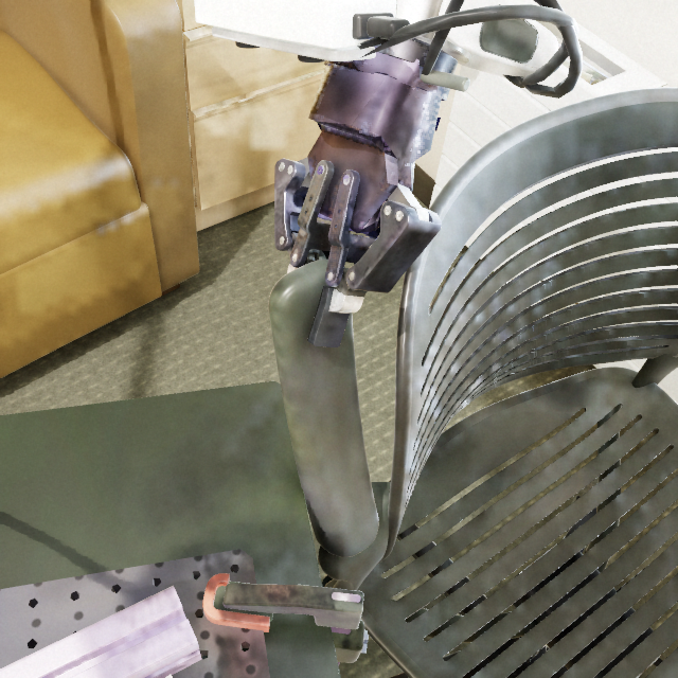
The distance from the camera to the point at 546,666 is 783 mm.
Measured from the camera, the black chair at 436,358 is 595 mm away.
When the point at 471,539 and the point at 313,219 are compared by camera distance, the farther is the point at 471,539.
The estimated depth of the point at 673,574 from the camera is 1331 mm.
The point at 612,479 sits 931 mm from the camera.
